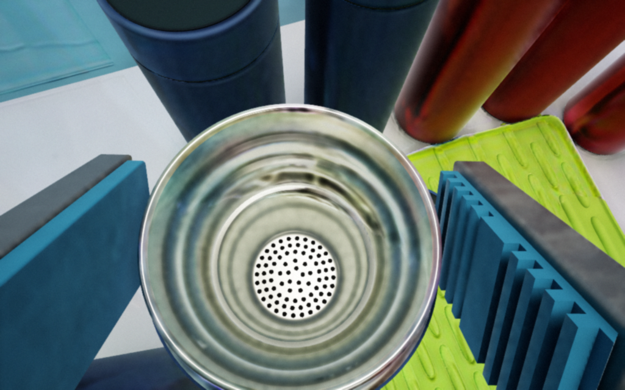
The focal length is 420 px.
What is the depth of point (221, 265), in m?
0.099
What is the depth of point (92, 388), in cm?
14.5
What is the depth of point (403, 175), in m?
0.080
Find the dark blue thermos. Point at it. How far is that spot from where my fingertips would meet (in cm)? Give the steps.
Where the fingertips would meet: pixel (293, 212), depth: about 8.4 cm
Dark blue thermos: pixel (303, 287), depth: about 12.0 cm
Forward = object depth - fingertip depth = 12.0 - 8.4 = 3.6 cm
Right of the fingertips: about 0.1 cm
Down from the fingertips: about 2.3 cm
Straight-line distance = sqrt(forward^2 + right^2 + down^2) = sqrt(3.6^2 + 0.1^2 + 2.3^2) = 4.3 cm
